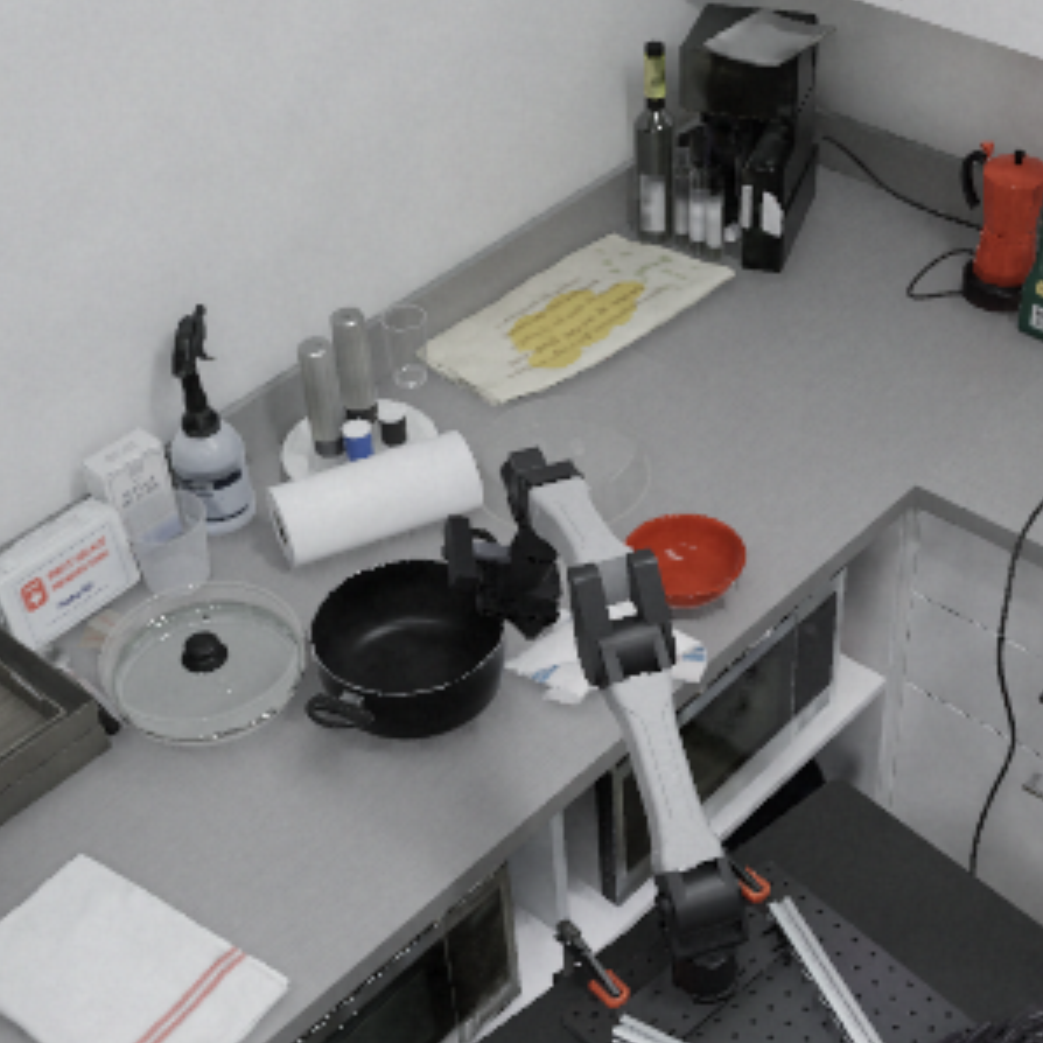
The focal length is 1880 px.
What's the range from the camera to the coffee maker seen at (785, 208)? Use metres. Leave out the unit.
3.03
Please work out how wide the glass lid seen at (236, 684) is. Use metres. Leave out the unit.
0.25
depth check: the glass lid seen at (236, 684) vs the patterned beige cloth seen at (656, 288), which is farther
patterned beige cloth
